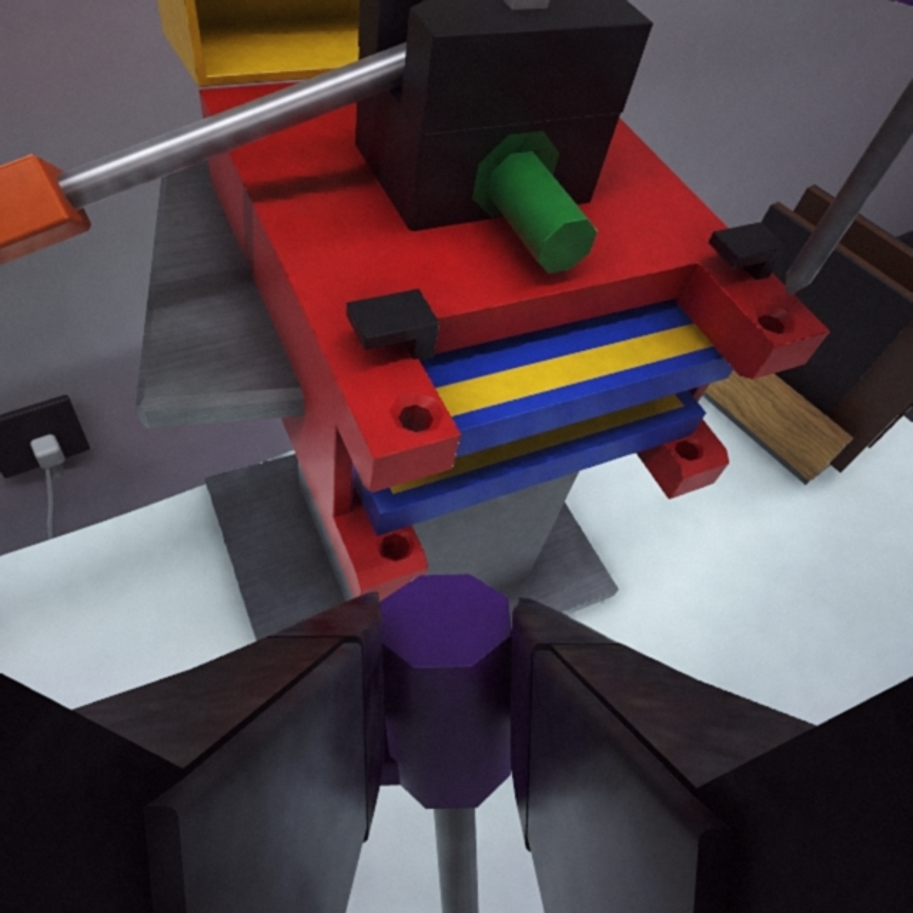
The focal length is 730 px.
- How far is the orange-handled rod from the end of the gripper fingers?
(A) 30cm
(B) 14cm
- (B)
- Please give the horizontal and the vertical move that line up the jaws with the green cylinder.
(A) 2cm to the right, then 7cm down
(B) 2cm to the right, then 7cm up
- (B)
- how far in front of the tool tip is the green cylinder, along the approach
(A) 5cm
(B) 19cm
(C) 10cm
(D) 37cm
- (C)
